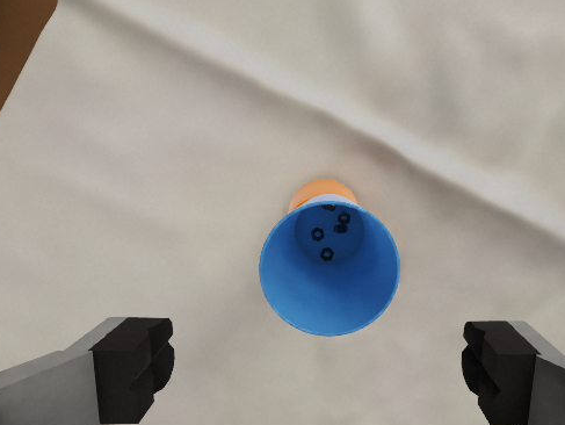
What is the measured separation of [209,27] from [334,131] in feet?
0.450

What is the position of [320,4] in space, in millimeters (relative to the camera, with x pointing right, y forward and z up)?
(36, 267, 175)

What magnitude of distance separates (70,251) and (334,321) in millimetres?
291

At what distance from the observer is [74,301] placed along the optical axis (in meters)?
0.360

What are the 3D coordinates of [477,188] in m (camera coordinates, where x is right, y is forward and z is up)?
(0.178, 0.269, 0.021)

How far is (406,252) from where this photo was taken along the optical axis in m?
0.296

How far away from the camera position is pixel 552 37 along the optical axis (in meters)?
0.238

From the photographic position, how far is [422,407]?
0.324 m

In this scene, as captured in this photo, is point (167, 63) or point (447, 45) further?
point (167, 63)

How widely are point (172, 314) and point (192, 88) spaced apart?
214 millimetres

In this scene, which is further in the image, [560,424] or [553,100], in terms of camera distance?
[553,100]

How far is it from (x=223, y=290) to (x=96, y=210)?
0.450ft

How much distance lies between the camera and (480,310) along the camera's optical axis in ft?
0.963

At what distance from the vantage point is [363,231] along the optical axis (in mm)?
215

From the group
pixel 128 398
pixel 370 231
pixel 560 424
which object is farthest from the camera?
pixel 370 231

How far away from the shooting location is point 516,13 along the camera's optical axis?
0.789 feet

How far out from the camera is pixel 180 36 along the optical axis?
289 mm
